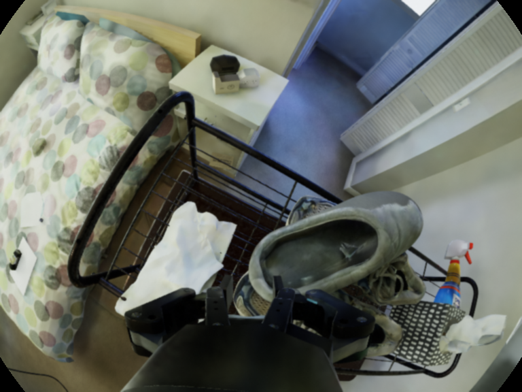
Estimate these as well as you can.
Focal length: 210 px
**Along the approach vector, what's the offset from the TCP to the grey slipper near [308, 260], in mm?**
Roughly 52 mm.

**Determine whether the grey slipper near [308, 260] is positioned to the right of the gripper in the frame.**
Yep.

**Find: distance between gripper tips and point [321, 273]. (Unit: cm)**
Roughly 9.1 cm.

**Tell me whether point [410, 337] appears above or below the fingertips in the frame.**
Below.

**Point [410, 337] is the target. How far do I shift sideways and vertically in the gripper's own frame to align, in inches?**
10.7 in to the right, then 6.4 in down.

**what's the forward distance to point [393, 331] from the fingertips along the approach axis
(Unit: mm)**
Roughly 39 mm.

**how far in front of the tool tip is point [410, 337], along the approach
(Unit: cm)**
Roughly 7.2 cm.

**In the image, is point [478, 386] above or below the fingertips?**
Below.

